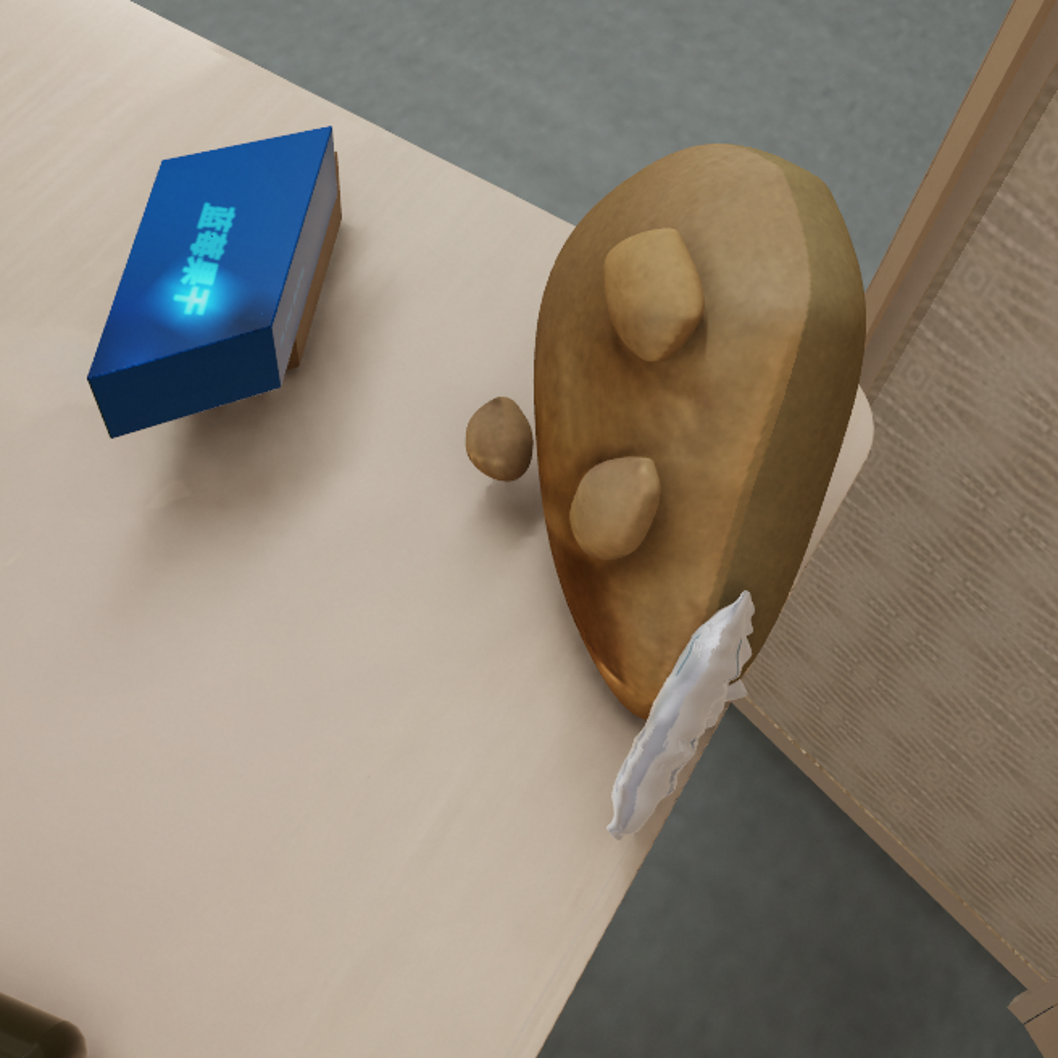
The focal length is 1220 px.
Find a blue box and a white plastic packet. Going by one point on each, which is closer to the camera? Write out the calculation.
Blue box: pixel (231, 233), depth ≈ 52.4 cm
White plastic packet: pixel (670, 745), depth ≈ 47.0 cm
Compare the depths: 47.0 < 52.4
Closer: white plastic packet
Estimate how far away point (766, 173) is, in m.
0.47
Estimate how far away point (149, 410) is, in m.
0.52
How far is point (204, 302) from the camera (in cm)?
50.6
